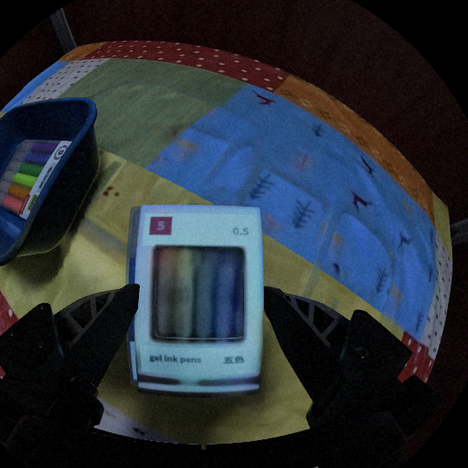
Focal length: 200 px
[request] distance from fingertips to the blue plastic storage tray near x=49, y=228?
[A] 131 millimeters
[B] 13 millimeters
[C] 28 millimeters
[D] 60 millimeters
[reply] A
